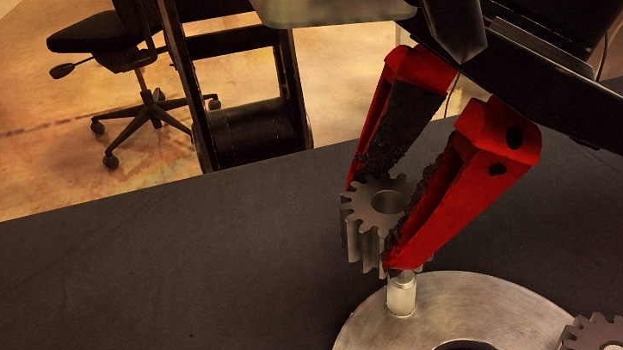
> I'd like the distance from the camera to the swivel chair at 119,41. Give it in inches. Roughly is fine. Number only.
69
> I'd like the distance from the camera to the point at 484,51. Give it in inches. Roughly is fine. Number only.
4
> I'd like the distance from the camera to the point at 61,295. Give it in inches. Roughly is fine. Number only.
10
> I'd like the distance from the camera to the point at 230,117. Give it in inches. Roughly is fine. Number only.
26
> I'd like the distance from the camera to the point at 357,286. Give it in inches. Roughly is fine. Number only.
10
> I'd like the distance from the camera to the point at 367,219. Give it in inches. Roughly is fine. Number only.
7
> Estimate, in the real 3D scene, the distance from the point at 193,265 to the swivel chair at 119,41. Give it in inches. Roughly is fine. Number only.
69
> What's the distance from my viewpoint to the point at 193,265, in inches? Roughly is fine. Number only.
11
